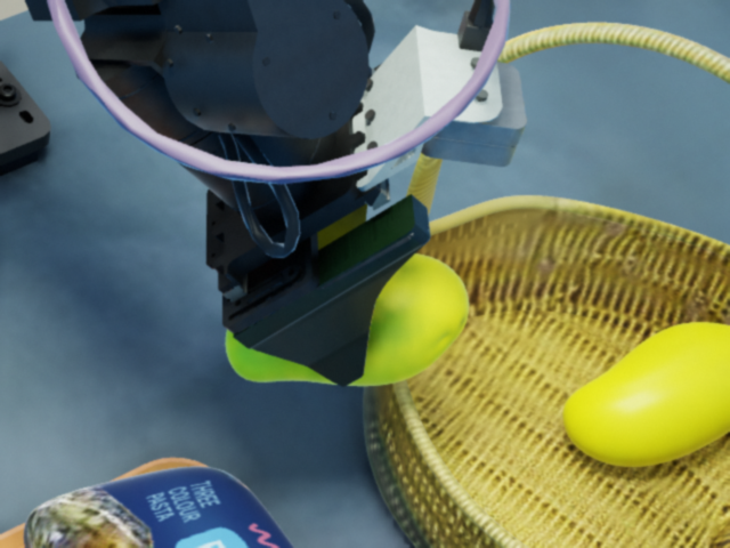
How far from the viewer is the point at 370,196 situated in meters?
0.833

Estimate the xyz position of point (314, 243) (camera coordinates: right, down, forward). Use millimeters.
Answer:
(-22, -13, 859)

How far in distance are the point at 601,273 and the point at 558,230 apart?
3.9 centimetres

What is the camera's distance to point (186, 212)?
1.126 metres

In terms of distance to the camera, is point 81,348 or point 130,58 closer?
point 130,58

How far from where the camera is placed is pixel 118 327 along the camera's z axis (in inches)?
42.13

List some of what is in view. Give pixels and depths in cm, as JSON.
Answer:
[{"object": "yellow mango", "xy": [676, 405], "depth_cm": 102.1}]

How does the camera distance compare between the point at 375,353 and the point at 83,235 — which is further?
the point at 83,235

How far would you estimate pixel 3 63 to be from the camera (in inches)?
46.38

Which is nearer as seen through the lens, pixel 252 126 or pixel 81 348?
pixel 252 126

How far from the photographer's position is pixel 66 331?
3.489ft

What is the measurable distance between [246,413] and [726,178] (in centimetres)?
34.8

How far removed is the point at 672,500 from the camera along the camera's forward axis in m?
1.046

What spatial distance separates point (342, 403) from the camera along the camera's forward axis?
3.477 ft

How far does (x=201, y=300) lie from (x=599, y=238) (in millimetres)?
221

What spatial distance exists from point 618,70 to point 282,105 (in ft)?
1.794

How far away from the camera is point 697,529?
1.037 metres

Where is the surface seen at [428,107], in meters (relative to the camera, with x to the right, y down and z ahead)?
(0.026, -0.068, 0.808)
